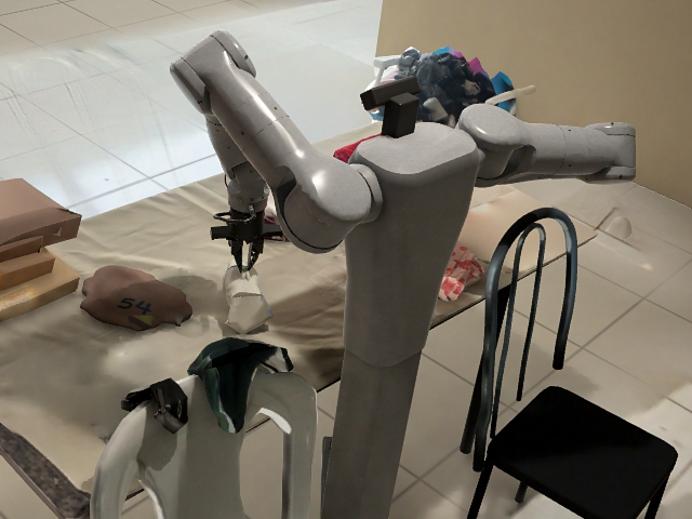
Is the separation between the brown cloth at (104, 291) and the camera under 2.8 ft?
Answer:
No.
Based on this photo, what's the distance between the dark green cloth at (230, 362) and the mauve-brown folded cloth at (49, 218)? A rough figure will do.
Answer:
Best guess: 2 ft.
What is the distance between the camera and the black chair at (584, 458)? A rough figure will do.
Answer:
Looks like 8 ft.
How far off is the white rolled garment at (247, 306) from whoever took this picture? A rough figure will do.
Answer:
Close to 7 ft.
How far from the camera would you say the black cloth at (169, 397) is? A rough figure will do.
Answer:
Somewhere near 5 ft.
